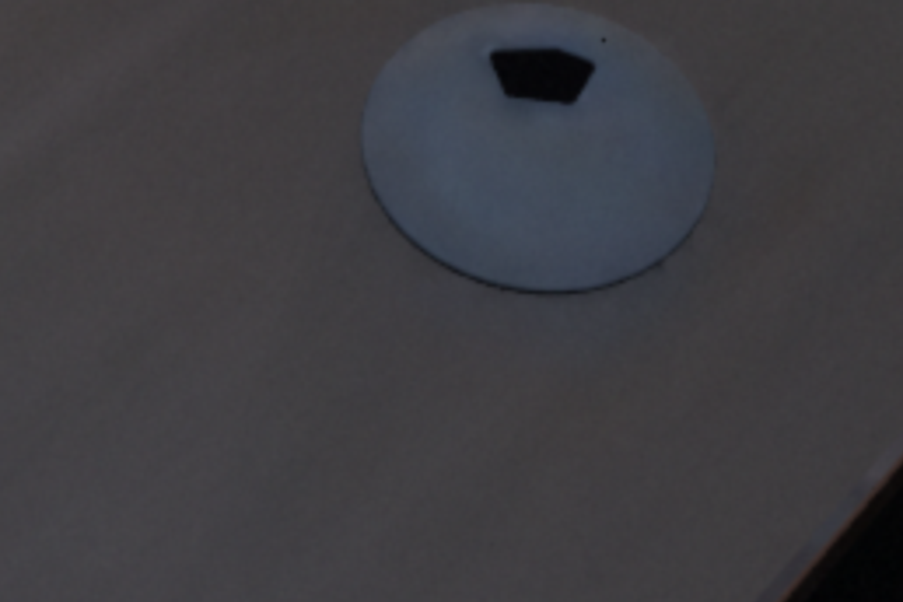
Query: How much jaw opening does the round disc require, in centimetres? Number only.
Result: 7.6
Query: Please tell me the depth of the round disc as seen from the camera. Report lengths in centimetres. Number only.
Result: 49.5
